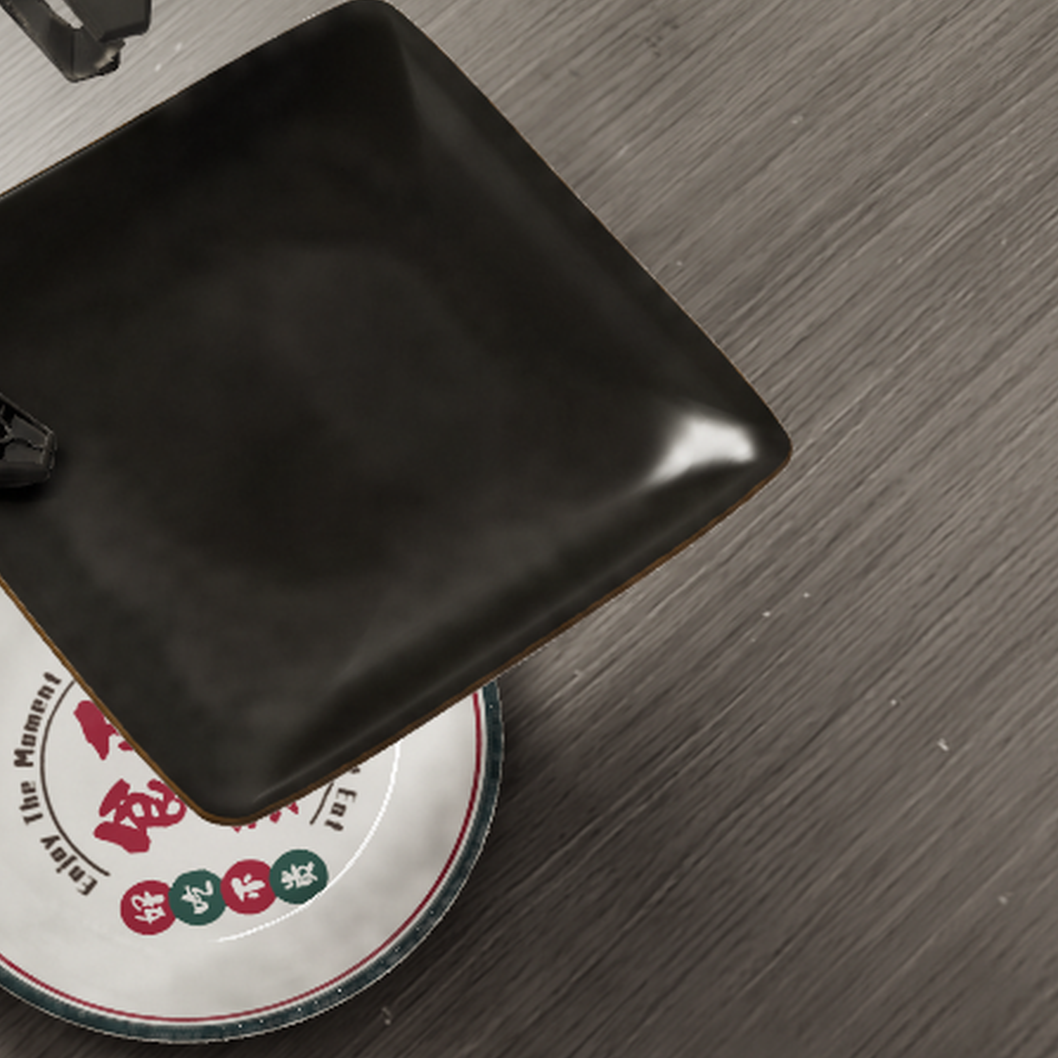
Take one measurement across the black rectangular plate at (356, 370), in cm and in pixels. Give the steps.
Actual size ≈ 20.5 cm
Edge pixels: (4, 593), (586, 205)
Size in pixels = √((586 - 4)² + (593 - 205)²) = 699 px
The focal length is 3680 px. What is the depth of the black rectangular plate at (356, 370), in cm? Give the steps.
Distance = focal length · actual size / size in pixels = 3680 · 20.5 / 699 = 107.9 cm
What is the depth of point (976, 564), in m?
1.23
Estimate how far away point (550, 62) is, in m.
1.31
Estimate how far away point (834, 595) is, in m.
1.23
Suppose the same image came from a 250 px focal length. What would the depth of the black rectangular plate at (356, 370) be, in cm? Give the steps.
Distance = focal length · actual size / size in pixels = 250 · 20.5 / 699 = 7.3 cm
